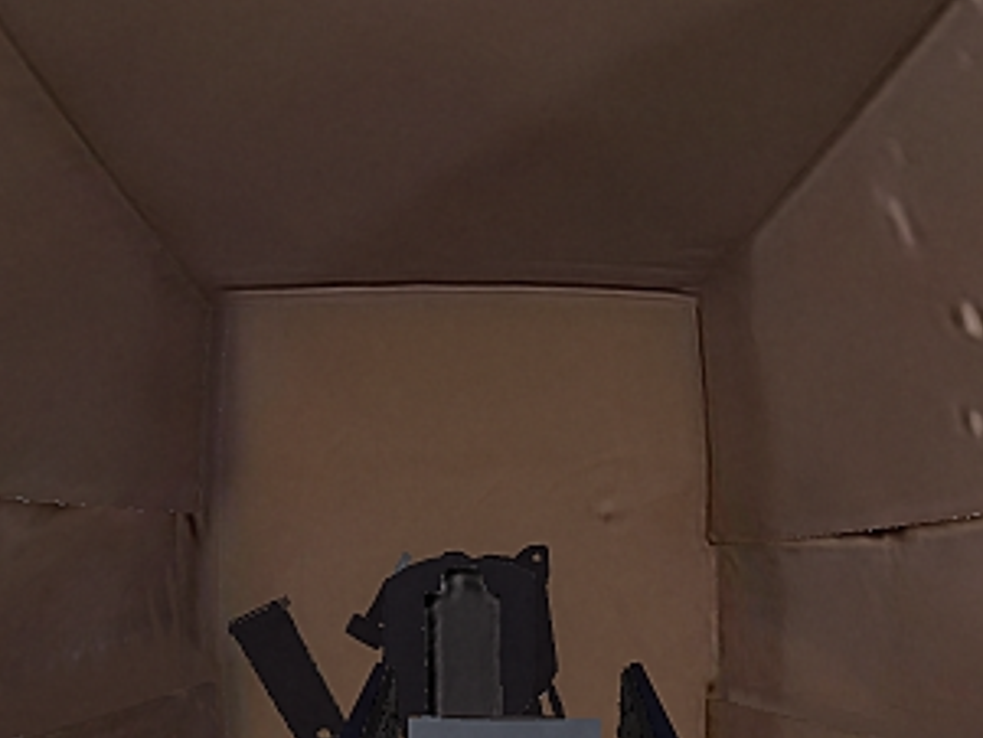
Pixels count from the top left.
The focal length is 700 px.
[request] Along the approach axis, how far is the point at (556, 259) ahead of the jaws? I need it in millimetres.
[reply] 153
[request] Does the black angled bracket located at (315, 710) appear on the left or right relative to the tool tip?
[reply] left
[request] Work out how the tool tip must move in its own frame to touch the point at (716, 720). I need it in millimetres. Use signs: + is right and up and forward.
[reply] [107, -85, 123]
[request] how much up/down does the arm need to go, in the gripper frame, to face the black angled bracket located at (315, 710) straight on
I need it in millimetres. Count up as positive.
[reply] -76
[request] The gripper must shift which way to line up with the point at (556, 259), left or right?
[reply] right
[request] how far forward along the approach axis is the black angled bracket located at (315, 710) relative to the finger tips
I need it in millimetres.
[reply] 120
